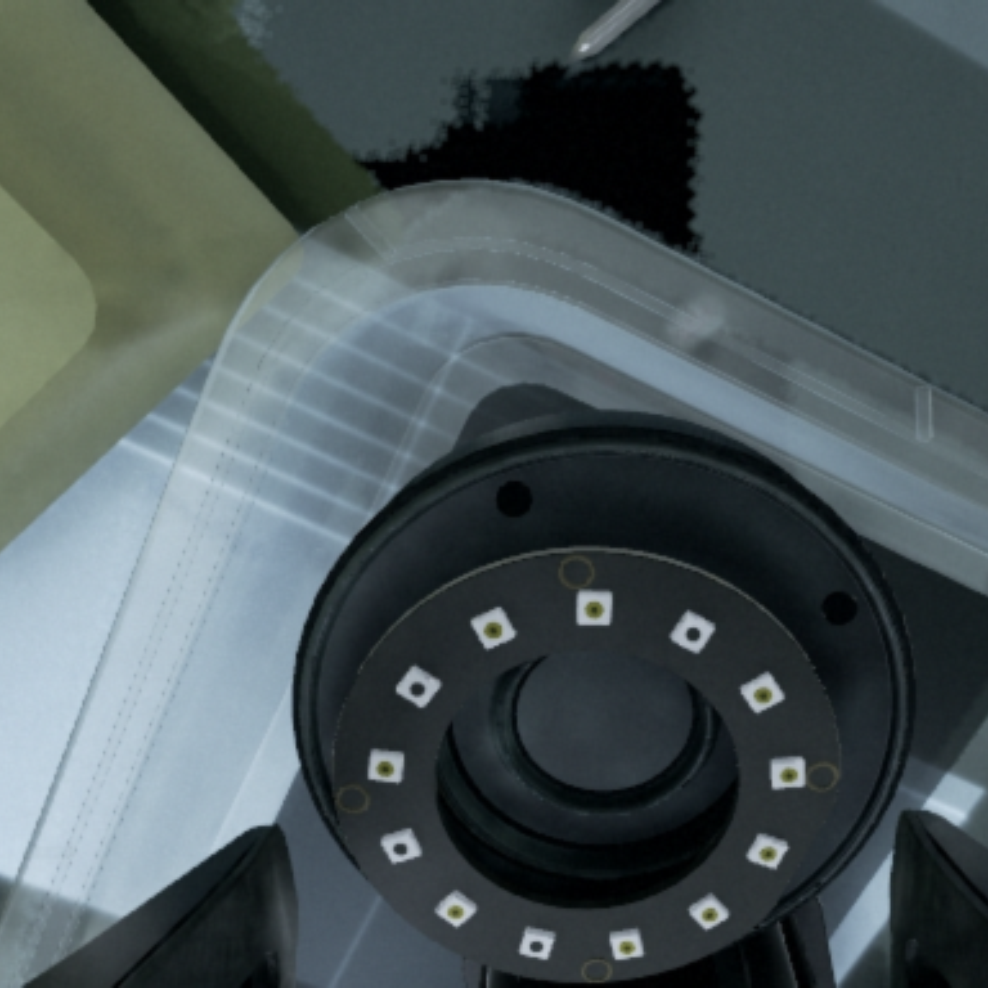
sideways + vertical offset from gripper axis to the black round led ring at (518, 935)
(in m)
Left: 0.008 m / down: 0.018 m
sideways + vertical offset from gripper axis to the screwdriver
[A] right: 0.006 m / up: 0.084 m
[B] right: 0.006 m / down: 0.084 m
A
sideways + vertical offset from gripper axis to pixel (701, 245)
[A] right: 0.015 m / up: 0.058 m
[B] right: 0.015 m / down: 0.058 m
A
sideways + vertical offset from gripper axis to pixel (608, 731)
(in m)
Right: 0.003 m / up: 0.004 m
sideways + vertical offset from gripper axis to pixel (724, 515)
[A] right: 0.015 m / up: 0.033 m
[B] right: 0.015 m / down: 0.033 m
A
